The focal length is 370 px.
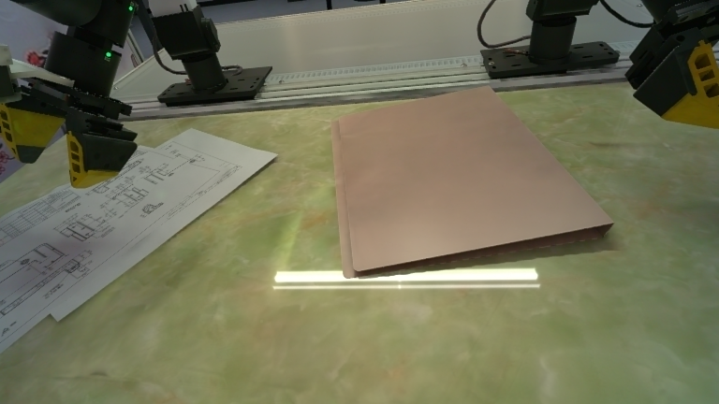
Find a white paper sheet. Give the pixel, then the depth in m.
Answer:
[22,285], 0.382 m

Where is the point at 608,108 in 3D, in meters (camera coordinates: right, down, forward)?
(0.340, -0.129, 0.503)

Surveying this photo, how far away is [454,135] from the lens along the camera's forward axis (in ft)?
1.554

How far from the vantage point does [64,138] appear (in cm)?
65.3

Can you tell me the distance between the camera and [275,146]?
53.8cm

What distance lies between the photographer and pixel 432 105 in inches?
21.42

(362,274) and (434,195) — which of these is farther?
(434,195)

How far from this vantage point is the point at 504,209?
36.0 centimetres

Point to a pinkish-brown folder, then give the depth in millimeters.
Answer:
(455, 186), 398 millimeters

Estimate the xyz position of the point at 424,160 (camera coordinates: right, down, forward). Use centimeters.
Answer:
(7.9, -5.0, 44.4)

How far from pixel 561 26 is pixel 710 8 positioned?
294 mm

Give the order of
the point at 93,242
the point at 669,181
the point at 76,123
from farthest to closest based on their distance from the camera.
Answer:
the point at 93,242 → the point at 669,181 → the point at 76,123

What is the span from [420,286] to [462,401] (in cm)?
9.7

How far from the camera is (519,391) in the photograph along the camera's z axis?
0.248m

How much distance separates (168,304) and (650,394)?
38.1cm

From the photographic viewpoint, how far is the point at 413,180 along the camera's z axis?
1.373 ft

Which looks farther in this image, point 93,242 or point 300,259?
point 93,242

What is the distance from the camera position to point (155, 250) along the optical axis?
40.1 centimetres

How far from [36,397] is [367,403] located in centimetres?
26.2
